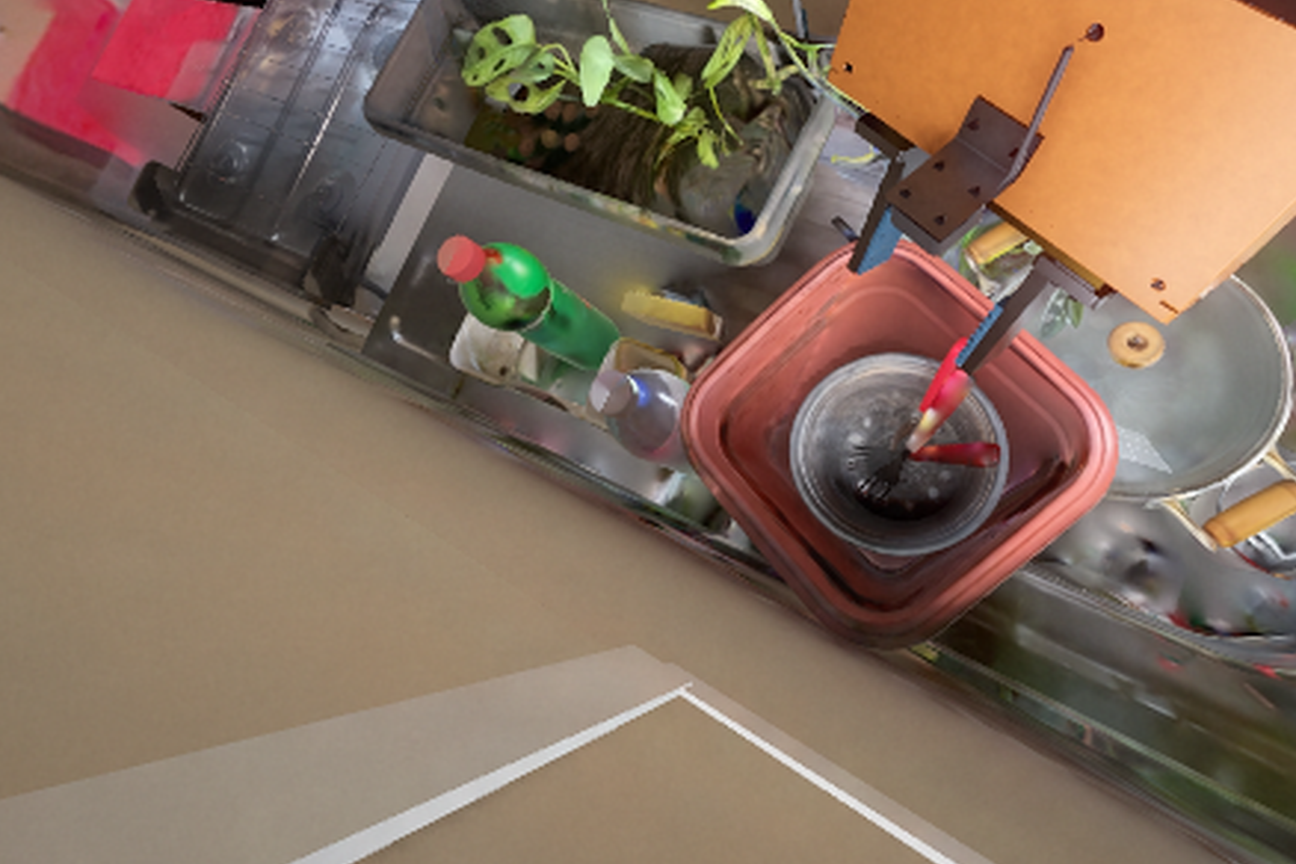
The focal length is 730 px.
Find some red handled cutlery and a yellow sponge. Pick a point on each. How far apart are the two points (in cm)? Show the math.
Red handled cutlery: pixel (951, 400), depth ≈ 53.5 cm
Yellow sponge: pixel (634, 303), depth ≈ 72.8 cm
Difference across the image ≈ 24.4 cm
Depth difference = 72.8 - 53.5 = 19.3 cm
Distance = √(difference across the image² + depth difference²) = √(24.4² + 19.3²) = 31.1 cm
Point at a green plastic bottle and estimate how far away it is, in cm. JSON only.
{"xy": [584, 341], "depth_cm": 72.3}
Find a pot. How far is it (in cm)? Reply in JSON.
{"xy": [1238, 525], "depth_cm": 53.8}
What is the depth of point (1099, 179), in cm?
23.1
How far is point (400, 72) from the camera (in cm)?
84.4
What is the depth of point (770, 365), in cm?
56.7
